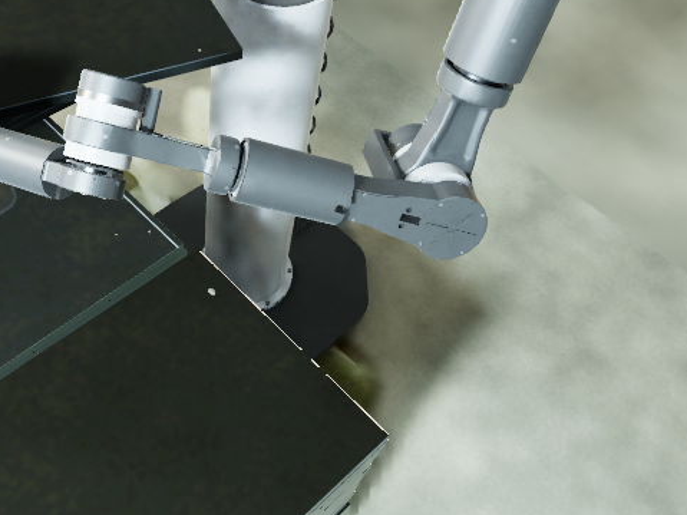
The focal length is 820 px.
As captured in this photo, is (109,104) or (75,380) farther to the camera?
(75,380)

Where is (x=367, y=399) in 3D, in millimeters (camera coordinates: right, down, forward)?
(51, 298, 1732)

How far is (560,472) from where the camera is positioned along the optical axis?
170.7 cm

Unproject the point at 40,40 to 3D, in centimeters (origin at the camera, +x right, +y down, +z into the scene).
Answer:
(-33.6, -24.0, 89.7)

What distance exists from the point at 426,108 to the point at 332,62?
30.2 cm

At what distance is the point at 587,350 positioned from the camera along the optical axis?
6.204 ft

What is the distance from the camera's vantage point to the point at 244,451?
1.000 meters

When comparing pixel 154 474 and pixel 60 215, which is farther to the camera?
pixel 60 215

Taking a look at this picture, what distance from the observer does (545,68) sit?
2456mm

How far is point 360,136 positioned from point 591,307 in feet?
2.382

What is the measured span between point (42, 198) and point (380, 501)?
876 mm

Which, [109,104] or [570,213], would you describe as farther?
[570,213]

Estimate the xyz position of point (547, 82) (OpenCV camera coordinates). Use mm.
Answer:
(597, -513, 2419)

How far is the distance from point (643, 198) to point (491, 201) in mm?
429

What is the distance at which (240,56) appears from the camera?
0.946 metres

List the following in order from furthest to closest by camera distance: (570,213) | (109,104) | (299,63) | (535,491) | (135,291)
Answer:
1. (570,213)
2. (535,491)
3. (299,63)
4. (135,291)
5. (109,104)

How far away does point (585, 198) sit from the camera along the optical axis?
2171mm

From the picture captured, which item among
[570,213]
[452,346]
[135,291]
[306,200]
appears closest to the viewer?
[306,200]

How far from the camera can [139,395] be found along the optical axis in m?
1.020

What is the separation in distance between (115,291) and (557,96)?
1669 millimetres

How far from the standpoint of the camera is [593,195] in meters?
2.181

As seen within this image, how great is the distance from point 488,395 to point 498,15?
118.2 cm

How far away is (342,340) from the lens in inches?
71.04
